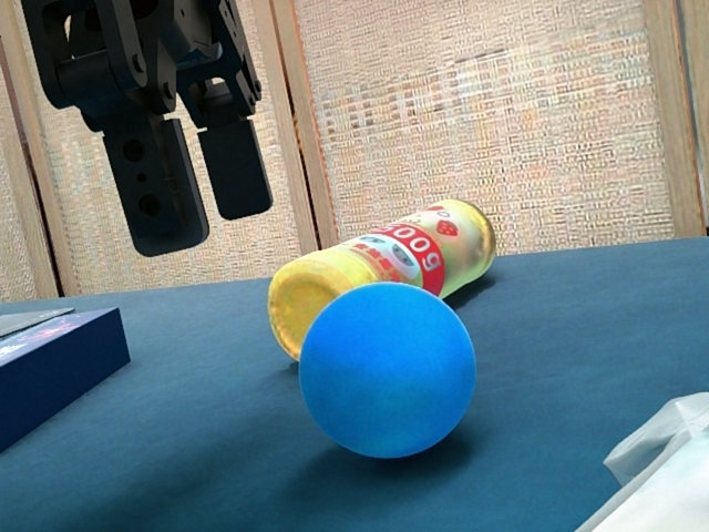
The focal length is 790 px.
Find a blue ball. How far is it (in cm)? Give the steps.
Pixel: (409, 365)
Edges: (299, 370), (476, 370)
Apparent size = 476 - 299 = 177 px
Physical size ≈ 6.1 cm
Depth = focal length · physical size / apparent size = 790 · 6.1 / 177 = 27.2 cm
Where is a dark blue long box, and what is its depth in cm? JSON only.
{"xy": [92, 344], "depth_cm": 48.7}
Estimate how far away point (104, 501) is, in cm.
30.1
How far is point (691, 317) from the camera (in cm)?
37.8
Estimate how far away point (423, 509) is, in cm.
24.3
